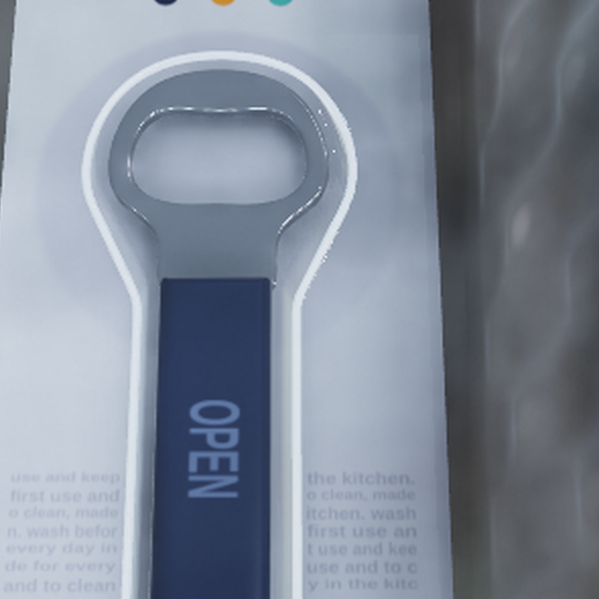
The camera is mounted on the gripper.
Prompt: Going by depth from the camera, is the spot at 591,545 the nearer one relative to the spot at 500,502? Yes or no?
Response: yes

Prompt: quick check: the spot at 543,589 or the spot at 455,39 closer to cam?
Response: The nearer to the camera, of the spot at 543,589 and the spot at 455,39, is the spot at 543,589.

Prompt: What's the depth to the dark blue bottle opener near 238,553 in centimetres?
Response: Seen from the camera, the dark blue bottle opener near 238,553 lies at a depth of 16.5 cm.

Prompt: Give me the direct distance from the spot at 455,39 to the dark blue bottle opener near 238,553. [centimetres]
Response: From the spot at 455,39 to the dark blue bottle opener near 238,553 it is 9.9 cm.

